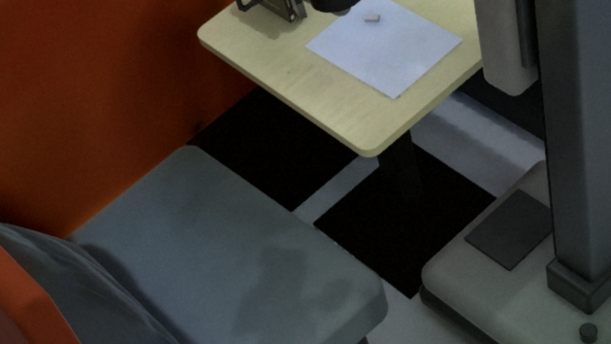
Prompt: Estimate the real-world distance between the spot at pixel <77, 252> and the spot at pixel <442, 125>.
Response: 1.22 m

Prompt: Depth estimate for the spot at pixel <510, 159>, please.
Response: 3.25 m

Prompt: Is the spot at pixel <506, 148> less than 1 m from the camera? Answer yes or no.
Response: no

Prompt: The spot at pixel <193, 118> is how far from the camera?
Response: 2.90 m

Prompt: Find the depth of the spot at pixel <216, 81>.
Response: 2.89 m

Prompt: Tell me by how much the spot at pixel <442, 125> is farther from the camera than the spot at pixel <77, 252>.
Response: 0.77 m

